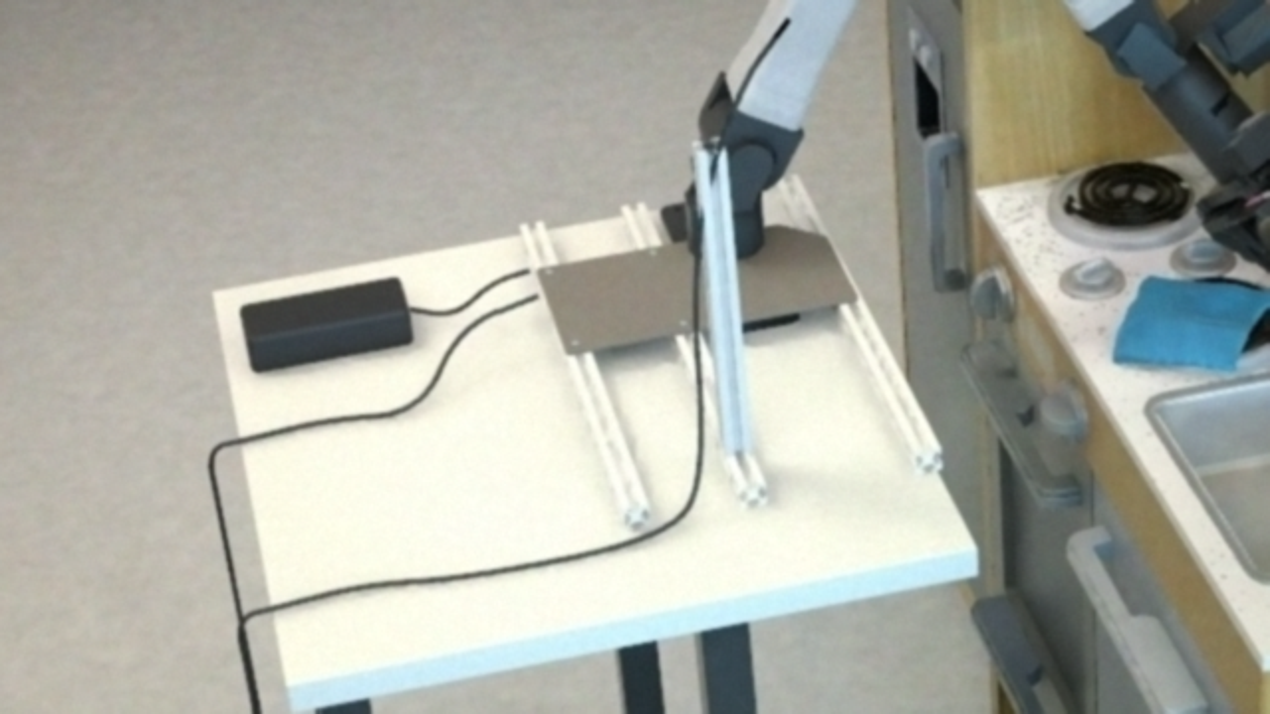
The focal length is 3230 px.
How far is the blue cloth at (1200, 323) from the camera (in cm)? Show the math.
True size ≈ 10.4 cm
Edge pixels: (1123, 319), (1254, 326)
Apparent size = √((1254 - 1123)² + (326 - 319)²) = 131 px
Distance = focal length · true size / apparent size = 3230 · 10.4 / 131 = 256.4 cm
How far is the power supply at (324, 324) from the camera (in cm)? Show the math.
True size ≈ 12.9 cm
Edge pixels: (244, 340), (408, 309)
Apparent size = √((408 - 244)² + (340 - 309)²) = 167 px
Distance = focal length · true size / apparent size = 3230 · 12.9 / 167 = 249.5 cm
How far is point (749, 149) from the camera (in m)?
2.49
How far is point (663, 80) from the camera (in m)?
4.32
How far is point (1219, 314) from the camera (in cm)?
255.1
